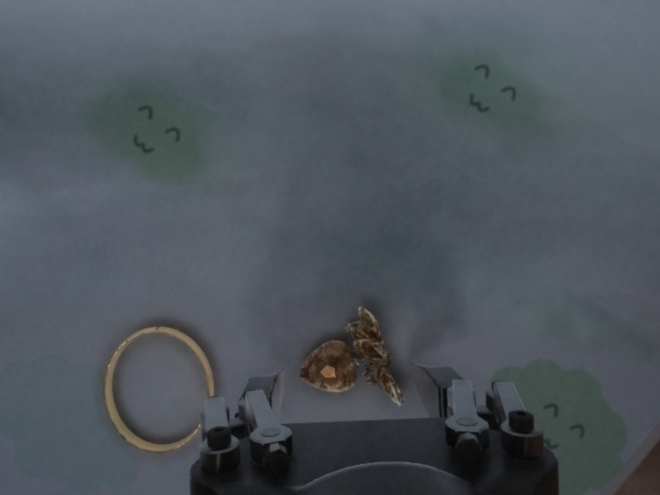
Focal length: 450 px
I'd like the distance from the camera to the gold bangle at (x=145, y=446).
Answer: ~23.2 centimetres
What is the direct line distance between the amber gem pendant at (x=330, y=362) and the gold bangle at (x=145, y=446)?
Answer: ~10.7 centimetres
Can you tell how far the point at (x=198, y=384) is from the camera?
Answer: ~23.7 centimetres
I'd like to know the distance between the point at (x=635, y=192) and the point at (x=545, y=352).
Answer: ~9.6 centimetres
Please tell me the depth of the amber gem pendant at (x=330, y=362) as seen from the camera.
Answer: ~22.6 centimetres
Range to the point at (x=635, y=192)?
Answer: ~23.9 centimetres
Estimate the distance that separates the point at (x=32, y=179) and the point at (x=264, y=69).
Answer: ~13.4 centimetres
